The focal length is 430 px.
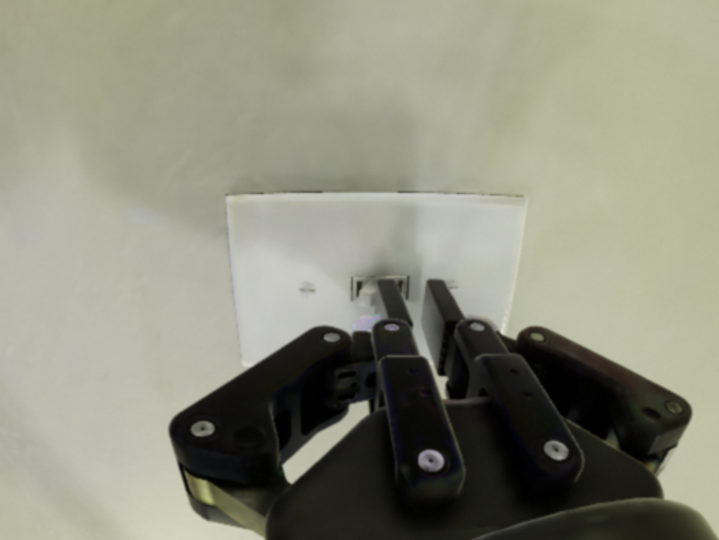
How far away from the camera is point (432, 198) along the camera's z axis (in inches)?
6.56

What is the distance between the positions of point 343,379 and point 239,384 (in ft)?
0.106

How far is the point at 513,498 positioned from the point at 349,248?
4.69 inches

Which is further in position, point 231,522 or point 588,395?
point 588,395

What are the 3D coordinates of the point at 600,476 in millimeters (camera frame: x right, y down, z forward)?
(50, 42, 72)

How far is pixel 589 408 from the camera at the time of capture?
0.113 m

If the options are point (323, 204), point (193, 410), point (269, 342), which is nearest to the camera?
point (193, 410)

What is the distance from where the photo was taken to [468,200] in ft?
0.550

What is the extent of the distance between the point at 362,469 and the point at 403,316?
6.7 cm

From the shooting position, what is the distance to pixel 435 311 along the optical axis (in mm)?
149

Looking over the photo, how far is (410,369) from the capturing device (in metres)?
0.096

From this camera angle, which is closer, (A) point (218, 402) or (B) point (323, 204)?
(A) point (218, 402)

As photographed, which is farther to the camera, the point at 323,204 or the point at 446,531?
the point at 323,204

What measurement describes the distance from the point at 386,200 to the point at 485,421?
0.322 feet

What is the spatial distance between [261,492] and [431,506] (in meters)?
0.033

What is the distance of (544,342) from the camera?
0.118 metres

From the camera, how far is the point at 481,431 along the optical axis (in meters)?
0.087

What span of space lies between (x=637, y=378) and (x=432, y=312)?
75 millimetres

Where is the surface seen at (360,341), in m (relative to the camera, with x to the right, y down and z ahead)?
(0.000, 0.021, 0.127)

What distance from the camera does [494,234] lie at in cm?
17.3

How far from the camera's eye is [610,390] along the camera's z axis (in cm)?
9.9

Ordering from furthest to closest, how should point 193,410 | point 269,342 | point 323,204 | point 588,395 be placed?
1. point 269,342
2. point 323,204
3. point 588,395
4. point 193,410

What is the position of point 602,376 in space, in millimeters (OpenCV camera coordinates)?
(66, 29, 102)
